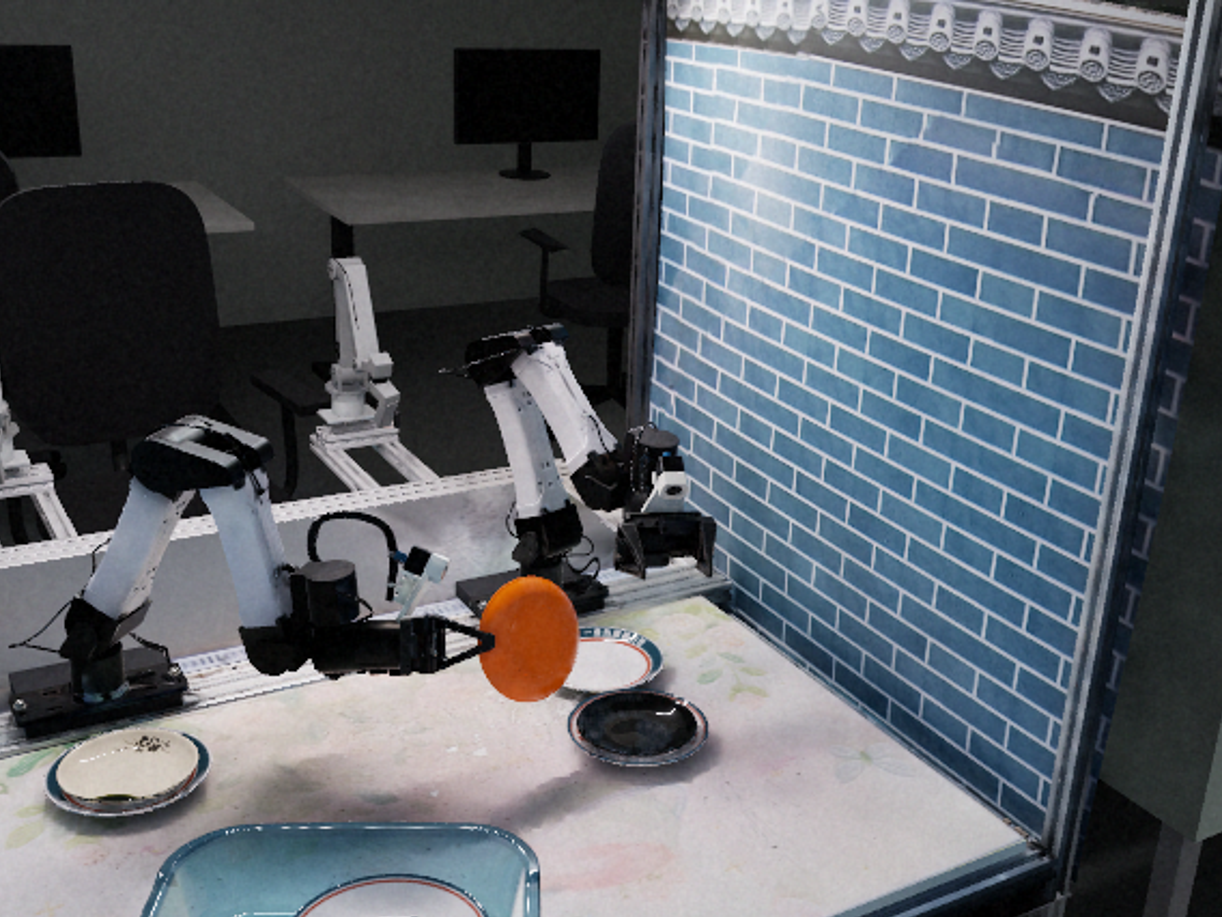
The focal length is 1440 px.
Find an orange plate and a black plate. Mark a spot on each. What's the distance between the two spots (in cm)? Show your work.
Orange plate: pixel (538, 636), depth: about 174.4 cm
Black plate: pixel (633, 726), depth: about 184.2 cm
Offset across the image: about 16.7 cm
Depth offset = 184.2 - 174.4 = 9.8 cm
Straight-line distance = sqrt(offset across the image^2 + depth offset^2) = sqrt(16.7^2 + 9.8^2) = 19.4 cm
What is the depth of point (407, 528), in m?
2.387
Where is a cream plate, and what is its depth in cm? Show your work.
Pixel: (171, 758)
Edges: (58, 767), (195, 767)
Span in the image = 195 - 58 = 137 px
True span: about 15.1 cm
Depth = focal length * true span / span in the image = 1440 * 15.1 / 137 = 158.7 cm
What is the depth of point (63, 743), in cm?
174.7
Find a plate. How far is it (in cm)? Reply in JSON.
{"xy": [52, 784], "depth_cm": 163.7}
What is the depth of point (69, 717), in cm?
176.0
